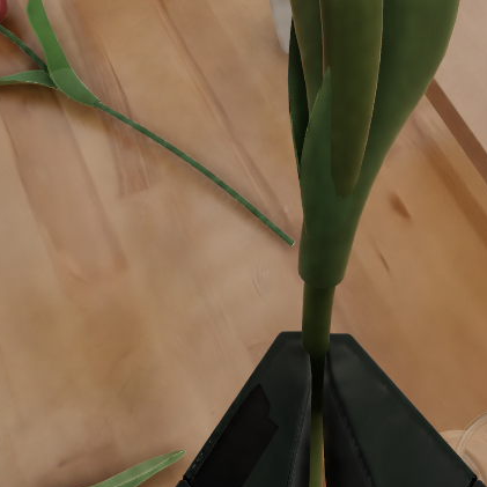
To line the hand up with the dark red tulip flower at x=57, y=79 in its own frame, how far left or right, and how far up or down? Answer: left by 16.0cm, then down by 3.5cm
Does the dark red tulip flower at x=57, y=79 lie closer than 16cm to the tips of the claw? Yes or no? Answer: no
